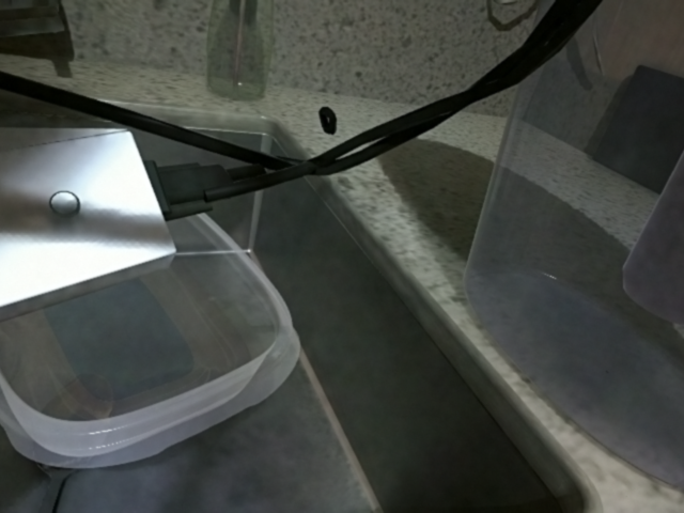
Question: distance camera the point at (459, 503)
Measure in m.
Answer: 0.231 metres.

Question: whats closer to the camera the soap bottle @ (236, 55) or the point at (46, 246)
Answer: The point at (46, 246) is in front.

Question: Give the depth of the point at (25, 257) relative to the camera. Measure in m.
Answer: Estimated at 0.113 metres.

Question: what depth is the point at (109, 159) at
Measure in m.
Answer: Looks like 0.125 metres.

Question: Distance between the point at (356, 68) and the soap bottle @ (236, 55) please
Measure in m.
Answer: Estimated: 0.187 metres.

Question: How far away does the point at (306, 89) sit from the point where this was shot in m?
Answer: Its depth is about 0.567 metres.

Question: Looking at this photo, what's the depth of the point at (356, 68) in m?
Answer: Close to 0.577 metres.

Question: The point at (463, 49) — depth in m?
Answer: The point at (463, 49) sits about 0.622 metres away.

